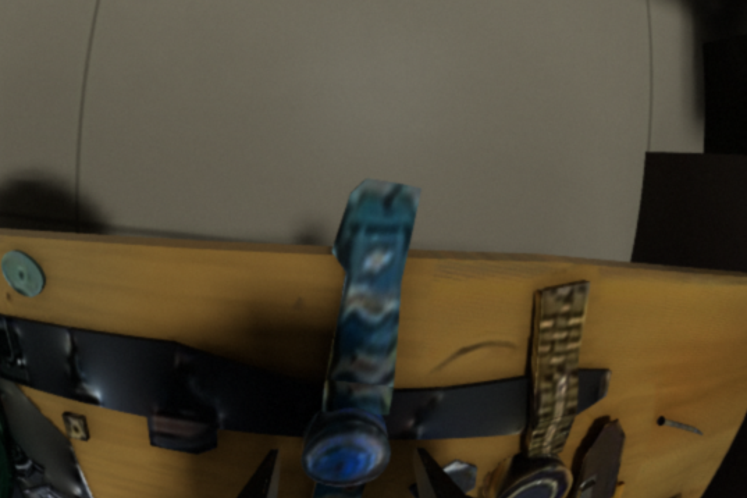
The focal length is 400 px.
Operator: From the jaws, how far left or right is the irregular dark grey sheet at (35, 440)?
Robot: left: 14 centimetres
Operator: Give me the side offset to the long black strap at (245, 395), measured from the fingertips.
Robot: left: 3 centimetres
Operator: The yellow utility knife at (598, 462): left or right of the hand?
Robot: right
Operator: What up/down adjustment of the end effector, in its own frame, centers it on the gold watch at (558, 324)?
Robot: up: 4 centimetres
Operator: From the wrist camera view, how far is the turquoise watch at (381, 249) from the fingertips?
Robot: 6 centimetres
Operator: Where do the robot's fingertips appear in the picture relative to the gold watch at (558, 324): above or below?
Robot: below
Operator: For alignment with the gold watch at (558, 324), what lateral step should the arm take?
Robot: right: 7 centimetres
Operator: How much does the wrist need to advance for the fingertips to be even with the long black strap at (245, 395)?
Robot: 1 centimetre
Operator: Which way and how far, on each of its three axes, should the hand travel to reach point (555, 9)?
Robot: right: 23 centimetres, up: 26 centimetres, forward: 27 centimetres
